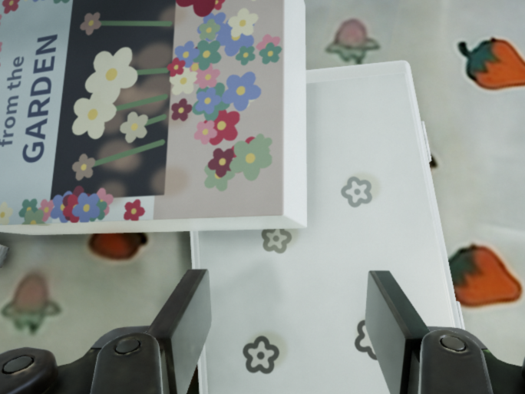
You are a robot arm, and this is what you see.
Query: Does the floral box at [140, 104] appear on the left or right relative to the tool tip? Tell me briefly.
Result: Left, no doubt.
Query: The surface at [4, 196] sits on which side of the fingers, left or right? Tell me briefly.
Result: Confirmed: left.
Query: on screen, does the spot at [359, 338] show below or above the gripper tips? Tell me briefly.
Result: The spot at [359, 338] appears below the gripper tips in the frame.
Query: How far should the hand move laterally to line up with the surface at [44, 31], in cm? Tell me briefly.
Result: 11.9 cm left.
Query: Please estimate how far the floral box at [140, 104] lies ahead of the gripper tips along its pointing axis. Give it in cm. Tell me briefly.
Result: Estimated 4.6 cm.
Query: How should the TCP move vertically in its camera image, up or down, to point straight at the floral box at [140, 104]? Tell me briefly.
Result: Looks like up.
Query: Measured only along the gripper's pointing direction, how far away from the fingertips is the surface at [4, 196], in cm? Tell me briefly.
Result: Approximately 4.6 cm.
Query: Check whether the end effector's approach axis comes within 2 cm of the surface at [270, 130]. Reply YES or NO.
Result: NO
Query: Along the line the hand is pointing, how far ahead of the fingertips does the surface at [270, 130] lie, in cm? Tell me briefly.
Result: About 2.6 cm.
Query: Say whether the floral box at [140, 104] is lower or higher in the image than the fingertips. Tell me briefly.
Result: In the image, the floral box at [140, 104] appears higher than the fingertips.
